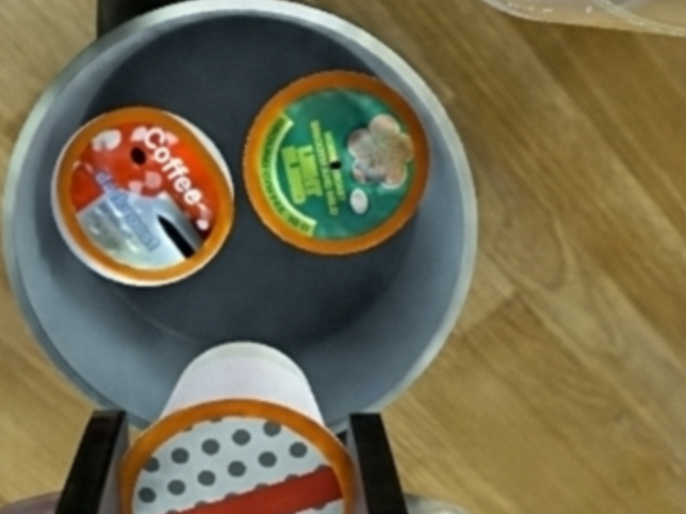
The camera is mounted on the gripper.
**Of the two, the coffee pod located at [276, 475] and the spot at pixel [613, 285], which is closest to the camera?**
the coffee pod located at [276, 475]

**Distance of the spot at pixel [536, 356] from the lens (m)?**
0.288 m

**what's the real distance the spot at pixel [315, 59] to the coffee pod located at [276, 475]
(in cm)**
14.1 cm

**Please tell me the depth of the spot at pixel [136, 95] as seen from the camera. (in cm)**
24.1 cm

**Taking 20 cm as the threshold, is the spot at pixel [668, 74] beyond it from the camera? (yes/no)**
yes

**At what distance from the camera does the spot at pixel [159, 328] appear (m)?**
0.264 m

